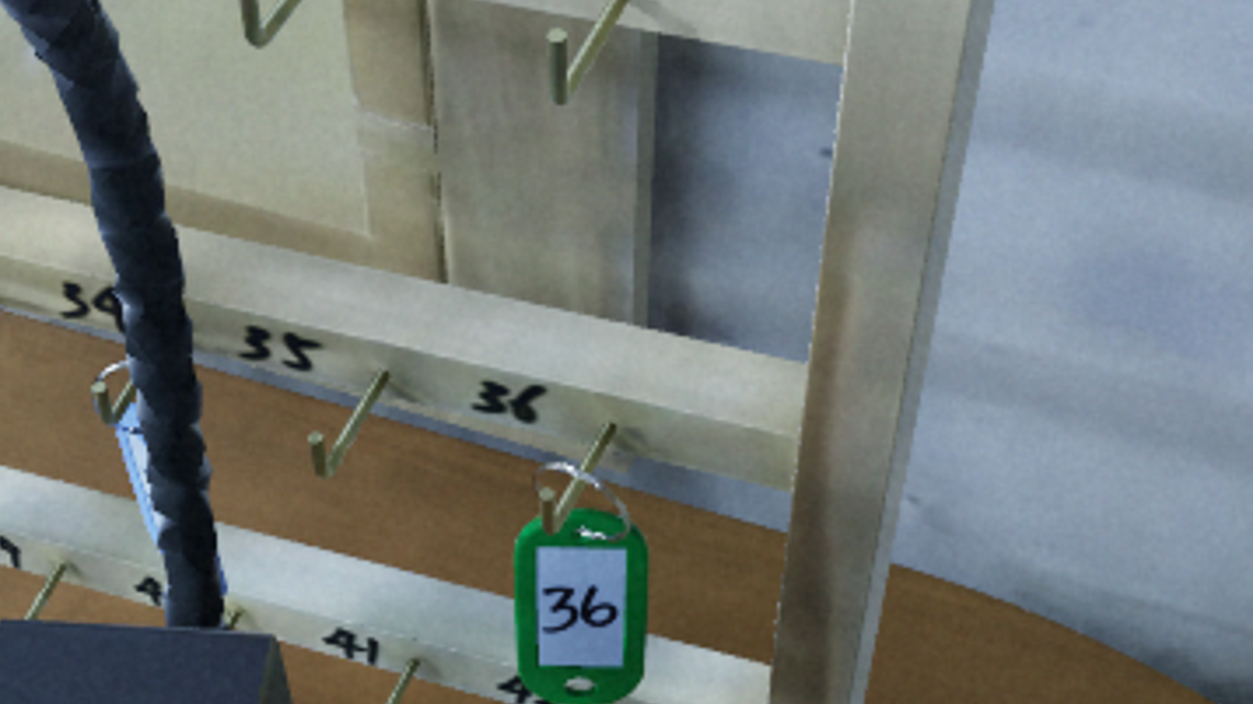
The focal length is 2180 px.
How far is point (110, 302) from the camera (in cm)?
37.3
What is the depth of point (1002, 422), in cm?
60.9
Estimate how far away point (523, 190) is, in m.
0.60
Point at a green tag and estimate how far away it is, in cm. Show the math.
Location: (575, 600)
Opposite edges: (515, 584), (647, 584)
Span in the image = 647 - 515 = 132 px
True span: about 2.2 cm
Distance = focal length * true span / span in the image = 2180 * 2.2 / 132 = 36.3 cm
